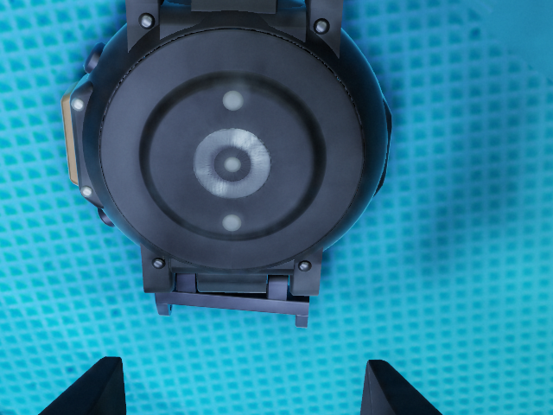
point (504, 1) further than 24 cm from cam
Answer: No
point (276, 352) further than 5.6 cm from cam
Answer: Yes
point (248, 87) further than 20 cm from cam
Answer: No
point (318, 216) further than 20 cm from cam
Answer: No
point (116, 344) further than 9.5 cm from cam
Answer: Yes
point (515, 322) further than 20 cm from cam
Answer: No
